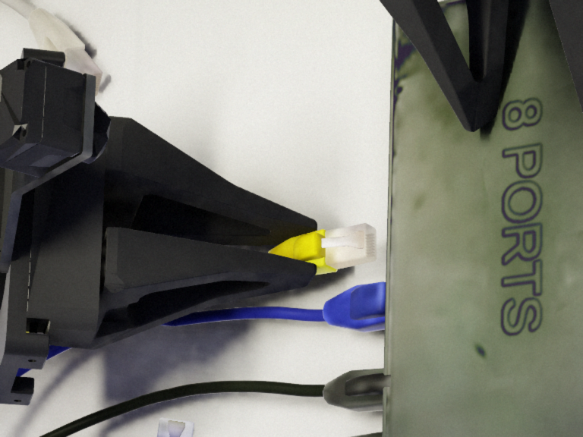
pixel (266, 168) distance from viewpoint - 0.77 meters
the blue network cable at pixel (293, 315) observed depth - 0.73 meters
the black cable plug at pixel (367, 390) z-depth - 0.69 meters
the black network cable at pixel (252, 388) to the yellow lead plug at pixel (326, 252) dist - 0.05 meters
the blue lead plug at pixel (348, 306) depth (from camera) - 0.71 meters
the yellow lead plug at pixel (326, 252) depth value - 0.73 meters
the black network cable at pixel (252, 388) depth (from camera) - 0.73 meters
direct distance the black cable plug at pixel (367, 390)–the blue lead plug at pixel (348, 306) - 0.03 meters
